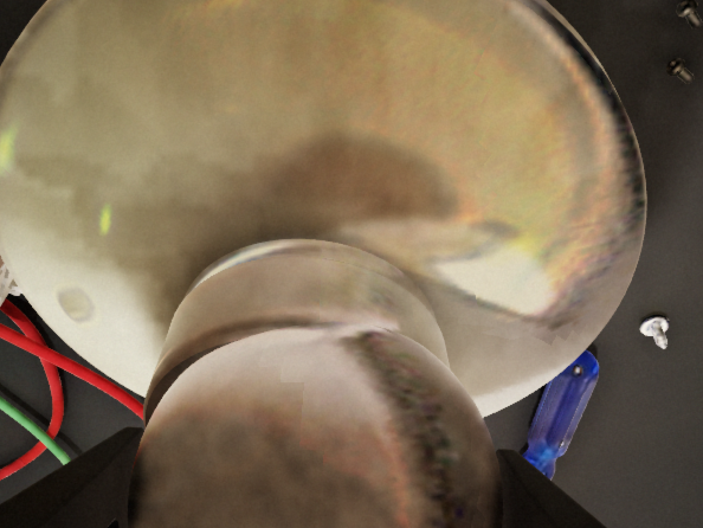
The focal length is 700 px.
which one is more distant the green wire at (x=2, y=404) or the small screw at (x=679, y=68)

The green wire sits farther back.

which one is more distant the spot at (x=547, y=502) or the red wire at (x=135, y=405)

The red wire at (x=135, y=405) sits farther back.

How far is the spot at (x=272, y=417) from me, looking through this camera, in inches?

The depth is 3.5 inches.

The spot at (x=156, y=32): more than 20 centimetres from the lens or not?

nope

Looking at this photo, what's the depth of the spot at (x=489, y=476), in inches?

It's 3.9 inches away.

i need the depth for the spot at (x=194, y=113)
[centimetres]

Depth: 11.8 centimetres.

